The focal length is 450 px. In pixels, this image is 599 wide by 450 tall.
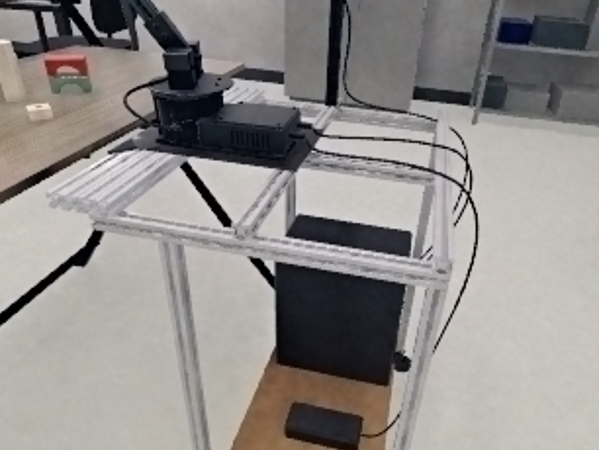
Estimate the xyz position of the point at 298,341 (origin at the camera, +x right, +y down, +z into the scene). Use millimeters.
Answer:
(4, 242, 945)

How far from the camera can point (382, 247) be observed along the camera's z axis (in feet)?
2.837

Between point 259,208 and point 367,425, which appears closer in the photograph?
point 259,208

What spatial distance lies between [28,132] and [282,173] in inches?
14.47

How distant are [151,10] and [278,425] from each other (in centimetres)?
73.5

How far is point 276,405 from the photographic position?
0.917 m

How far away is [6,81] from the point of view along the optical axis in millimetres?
752

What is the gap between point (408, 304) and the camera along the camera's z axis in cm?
107.7

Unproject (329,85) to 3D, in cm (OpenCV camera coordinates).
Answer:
(6.0, -25.6, 81.6)

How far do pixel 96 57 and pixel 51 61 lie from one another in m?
0.299

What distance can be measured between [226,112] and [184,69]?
0.261 ft

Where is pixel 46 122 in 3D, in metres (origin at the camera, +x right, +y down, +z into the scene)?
(-0.367, -0.152, 0.696)

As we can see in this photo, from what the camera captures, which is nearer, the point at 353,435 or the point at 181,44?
the point at 181,44

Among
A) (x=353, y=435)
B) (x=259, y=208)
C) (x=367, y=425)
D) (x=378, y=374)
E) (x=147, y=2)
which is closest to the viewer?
(x=259, y=208)

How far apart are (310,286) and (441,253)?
45.1 centimetres

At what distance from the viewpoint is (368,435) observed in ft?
2.740

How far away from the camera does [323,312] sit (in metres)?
0.885

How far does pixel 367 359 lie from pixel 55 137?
672mm

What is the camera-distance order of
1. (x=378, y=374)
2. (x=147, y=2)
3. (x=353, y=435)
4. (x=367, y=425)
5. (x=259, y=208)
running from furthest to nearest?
(x=378, y=374)
(x=367, y=425)
(x=353, y=435)
(x=147, y=2)
(x=259, y=208)

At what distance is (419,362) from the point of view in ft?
1.688

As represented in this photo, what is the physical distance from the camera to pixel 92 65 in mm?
1001

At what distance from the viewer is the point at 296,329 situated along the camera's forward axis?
92.9 centimetres

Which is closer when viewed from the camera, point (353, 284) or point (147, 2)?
point (147, 2)
